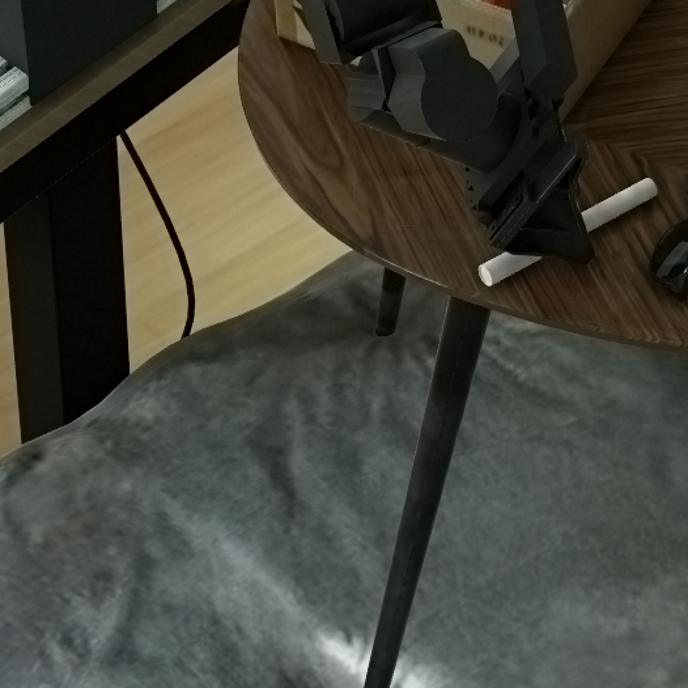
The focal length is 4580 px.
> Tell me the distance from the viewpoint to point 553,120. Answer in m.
Point 553,120 sits about 3.08 m away.
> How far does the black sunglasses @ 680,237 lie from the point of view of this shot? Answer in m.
Roughly 3.15 m.
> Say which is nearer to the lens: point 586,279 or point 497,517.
Going with point 586,279.
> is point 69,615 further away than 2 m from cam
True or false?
true
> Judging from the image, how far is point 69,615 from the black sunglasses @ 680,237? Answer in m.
approx 0.69 m
